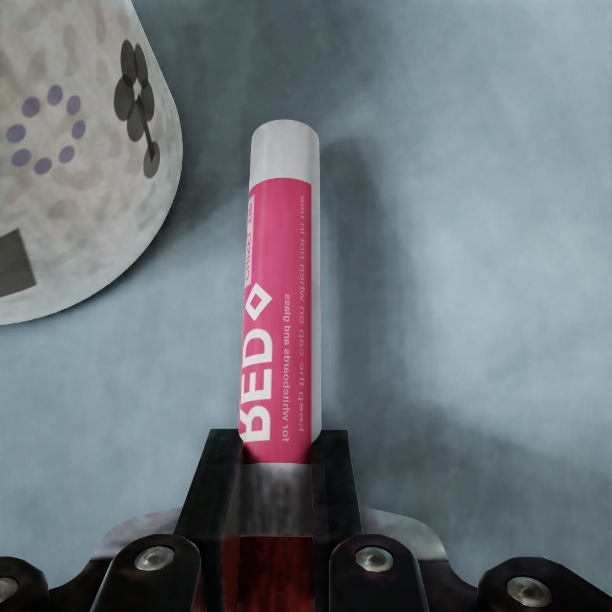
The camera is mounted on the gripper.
### Please compare the surface at (405,160) and the marker seen at (278,211) and say which is nearer to the camera. Reply in plain English.
Out of the surface at (405,160) and the marker seen at (278,211), closest to the camera is the marker seen at (278,211).

### How far are the surface at (309,64) and the marker seen at (278,211) from each other (inches)? Round it. Reply in plain English.
Measured point to point, the surface at (309,64) and the marker seen at (278,211) are 3 inches apart.

### Say the depth of the surface at (183,447). Answer in inches. Round it. Reply in plain English.
The surface at (183,447) has a depth from the camera of 6 inches.

